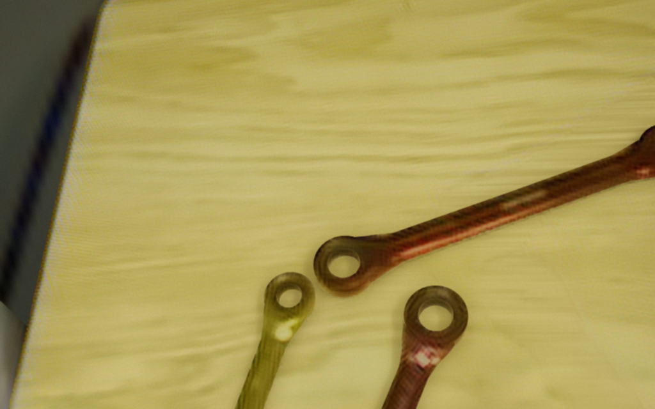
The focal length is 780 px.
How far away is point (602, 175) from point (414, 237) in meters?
0.090

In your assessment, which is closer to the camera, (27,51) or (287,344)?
(287,344)

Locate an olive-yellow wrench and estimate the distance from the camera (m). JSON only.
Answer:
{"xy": [251, 395], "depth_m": 0.324}

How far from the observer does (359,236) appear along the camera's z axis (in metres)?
0.352

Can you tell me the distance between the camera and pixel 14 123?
19.78 inches

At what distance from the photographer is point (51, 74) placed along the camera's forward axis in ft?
1.688

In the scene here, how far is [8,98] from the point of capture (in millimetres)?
491

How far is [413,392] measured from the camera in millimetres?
316

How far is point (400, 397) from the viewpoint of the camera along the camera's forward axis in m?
0.315

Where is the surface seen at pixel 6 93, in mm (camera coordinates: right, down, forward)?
(-200, -69, 488)

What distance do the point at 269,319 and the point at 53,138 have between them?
27.9 centimetres

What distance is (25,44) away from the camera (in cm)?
48.5

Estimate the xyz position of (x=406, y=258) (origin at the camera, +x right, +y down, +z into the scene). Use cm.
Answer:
(3.5, 2.4, 34.6)

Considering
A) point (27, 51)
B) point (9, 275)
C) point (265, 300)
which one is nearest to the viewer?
point (265, 300)

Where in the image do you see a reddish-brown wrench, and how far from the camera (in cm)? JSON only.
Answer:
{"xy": [375, 250], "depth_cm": 34.6}

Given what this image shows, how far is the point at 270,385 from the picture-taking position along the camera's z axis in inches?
12.85

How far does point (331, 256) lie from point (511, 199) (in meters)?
0.085

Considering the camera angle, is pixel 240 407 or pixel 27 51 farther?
pixel 27 51

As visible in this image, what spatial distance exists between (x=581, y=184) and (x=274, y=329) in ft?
0.497
